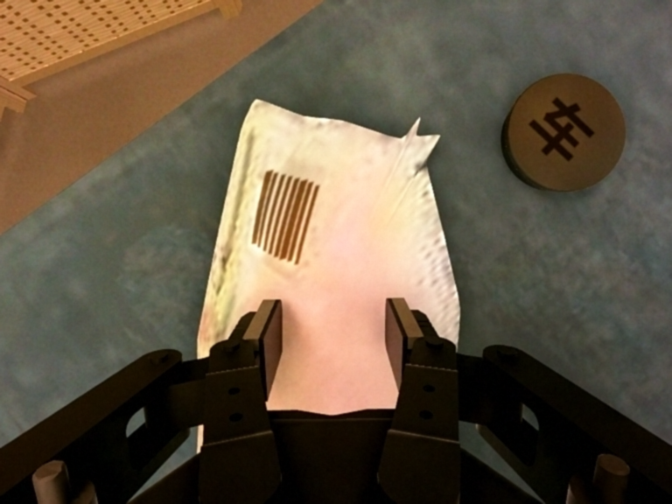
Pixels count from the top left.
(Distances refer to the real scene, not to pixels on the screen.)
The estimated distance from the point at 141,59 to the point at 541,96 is 100.9 centimeters.
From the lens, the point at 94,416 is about 8.5 centimeters away.
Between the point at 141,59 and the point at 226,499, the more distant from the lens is the point at 141,59.
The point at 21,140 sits 92.7 centimeters from the camera.
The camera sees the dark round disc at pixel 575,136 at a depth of 17.6 centimeters.
